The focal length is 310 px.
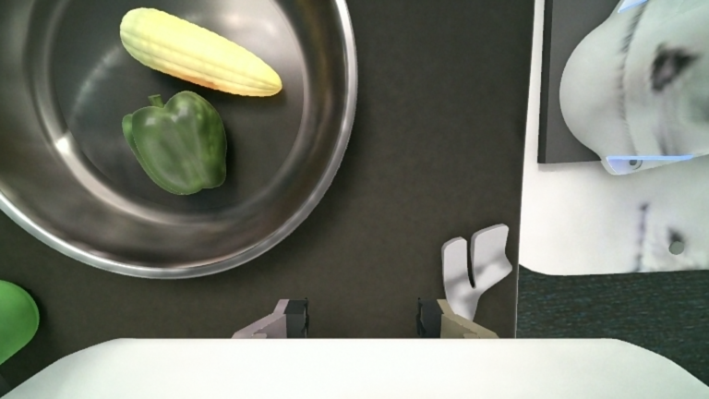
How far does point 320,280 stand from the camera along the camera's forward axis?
23.4 cm

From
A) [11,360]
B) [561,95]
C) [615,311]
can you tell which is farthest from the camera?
[615,311]

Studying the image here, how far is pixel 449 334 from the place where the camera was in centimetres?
14.0

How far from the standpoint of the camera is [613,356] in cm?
10.1

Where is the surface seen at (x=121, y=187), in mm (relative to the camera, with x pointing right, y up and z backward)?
(-165, 8, -219)

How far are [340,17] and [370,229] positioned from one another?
13.6cm

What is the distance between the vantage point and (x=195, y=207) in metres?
0.22

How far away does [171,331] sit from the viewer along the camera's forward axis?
0.790ft

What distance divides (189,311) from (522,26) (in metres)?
0.31

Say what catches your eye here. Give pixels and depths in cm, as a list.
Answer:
- yellow corn (174,54): 17.5 cm
- dark green capsicum (186,126): 17.2 cm
- grey cutlery (483,260): 22.3 cm

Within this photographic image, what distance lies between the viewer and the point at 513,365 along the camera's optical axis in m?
0.10

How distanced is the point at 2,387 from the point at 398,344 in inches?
4.97

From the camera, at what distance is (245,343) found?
0.354 ft

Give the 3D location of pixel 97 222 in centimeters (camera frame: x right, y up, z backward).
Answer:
(-17.2, -1.5, -20.8)

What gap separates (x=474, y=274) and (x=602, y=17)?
1.031ft

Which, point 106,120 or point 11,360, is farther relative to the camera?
point 11,360

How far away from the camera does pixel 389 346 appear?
0.10 metres

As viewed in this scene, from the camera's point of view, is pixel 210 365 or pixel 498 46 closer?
pixel 210 365
